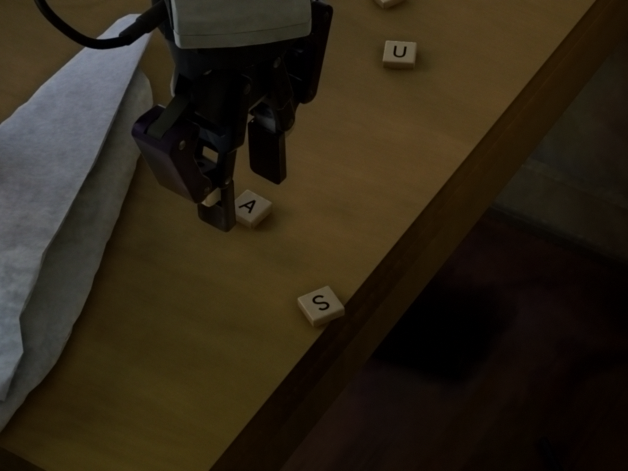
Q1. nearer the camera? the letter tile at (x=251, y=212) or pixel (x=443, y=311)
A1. The letter tile at (x=251, y=212), it seems.

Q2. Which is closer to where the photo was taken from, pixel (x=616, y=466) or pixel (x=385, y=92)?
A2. Pretty sure it's pixel (x=385, y=92).

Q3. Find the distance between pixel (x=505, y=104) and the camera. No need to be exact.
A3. It's about 1.2 m away.

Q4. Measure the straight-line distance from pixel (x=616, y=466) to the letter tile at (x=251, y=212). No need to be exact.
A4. Looks like 0.9 m.

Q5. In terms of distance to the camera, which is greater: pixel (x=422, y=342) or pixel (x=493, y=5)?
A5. pixel (x=422, y=342)

